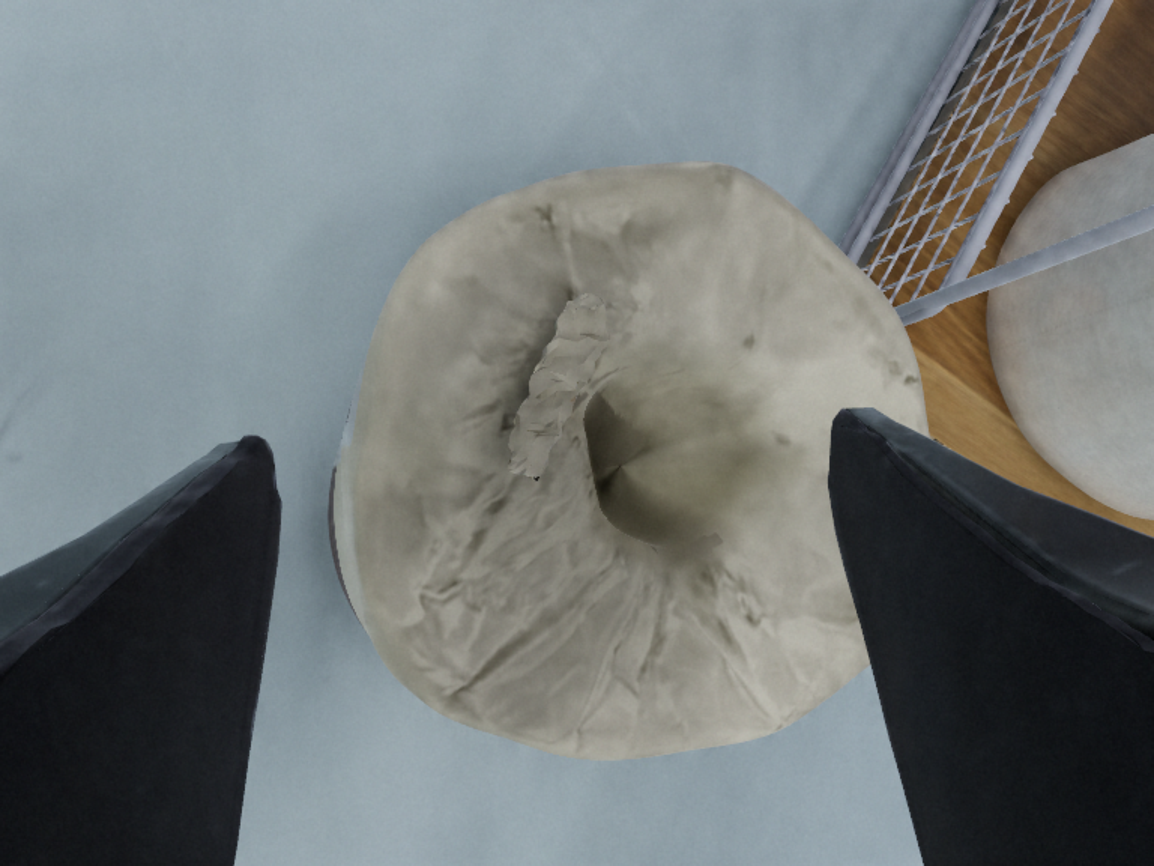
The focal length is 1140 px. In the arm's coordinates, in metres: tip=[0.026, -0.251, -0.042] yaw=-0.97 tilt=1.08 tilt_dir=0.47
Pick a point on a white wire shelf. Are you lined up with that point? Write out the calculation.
White wire shelf: at (876, 194)
Spot straight below the gripper: (488, 446)
Gap right in the image ~ 0.144 m
Gap up in the image ~ 0.083 m
Image right, in the arm's axes = (cos(yaw), sin(yaw)) = (cos(-0.97), sin(-0.97)) = (0.565, -0.825)
Image up, in the arm's axes = (-sin(yaw), cos(yaw)) = (0.825, 0.565)
Move = gap right * image right + gap up * image up = 0.144 * (0.565, -0.825) + 0.083 * (0.825, 0.565) = (0.150, -0.072) m
New position = tip + move = (0.026, -0.251) + (0.150, -0.072) = (0.176, -0.323) m
Length of the move = sqrt(0.150**2 + (-0.072)**2) = 0.166 m
Lined up (within 0.02 m)? 0.166 >= 0.02, so no
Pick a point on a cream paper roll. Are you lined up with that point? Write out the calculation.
Cream paper roll: at (651, 582)
Spot straight below the gripper: (488, 446)
Gap right in the image ~ 0.030 m
Gap up in the image ~ -0.025 m
Image right, in the arm's axes = (cos(yaw), sin(yaw)) = (cos(-0.97), sin(-0.97)) = (0.565, -0.825)
Image up, in the arm's axes = (-sin(yaw), cos(yaw)) = (0.825, 0.565)
Move = gap right * image right + gap up * image up = 0.030 * (0.565, -0.825) + (-0.025) * (0.825, 0.565) = (-0.004, -0.039) m
New position = tip + move = (0.026, -0.251) + (-0.004, -0.039) = (0.022, -0.290) m
Length of the move = sqrt((-0.004)**2 + (-0.039)**2) = 0.039 m
Lined up (within 0.02 m)? 0.039 >= 0.02, so no
